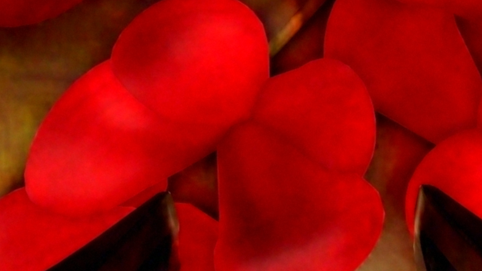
- how far should the hand go to the side and up or down to be in front of the point at x=188, y=141
- left: 35 millimetres, up: 6 millimetres
- how far should the hand go to the side and up or down to be in front of the point at x=285, y=44
- left: 3 millimetres, up: 27 millimetres
- Given the gripper's current pointing direction, how far ahead of the fingertips is the point at x=188, y=141?
- 24 millimetres
- Advance the TCP 46 millimetres along its approach direction: would it remain short of the point at x=285, y=44? (yes/no)
- yes
